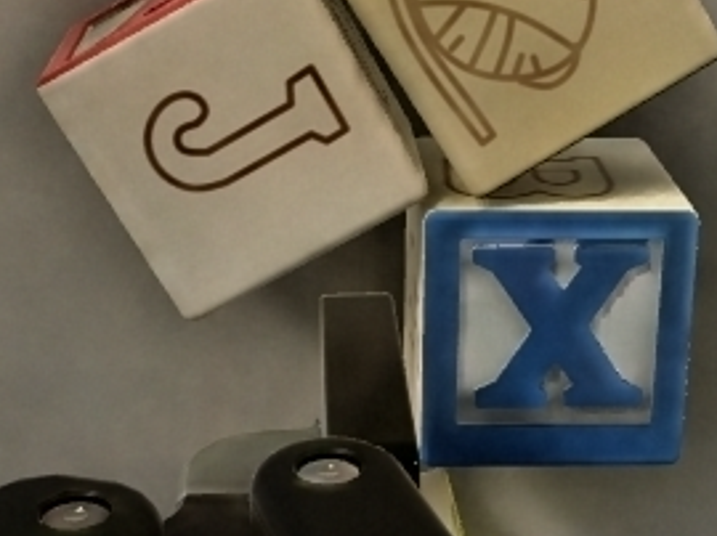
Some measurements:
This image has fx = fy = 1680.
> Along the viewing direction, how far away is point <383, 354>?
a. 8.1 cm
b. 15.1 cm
b
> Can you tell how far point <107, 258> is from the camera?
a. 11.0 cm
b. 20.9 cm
b
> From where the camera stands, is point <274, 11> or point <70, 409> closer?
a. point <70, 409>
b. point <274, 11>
b
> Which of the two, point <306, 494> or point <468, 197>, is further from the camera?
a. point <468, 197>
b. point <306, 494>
a
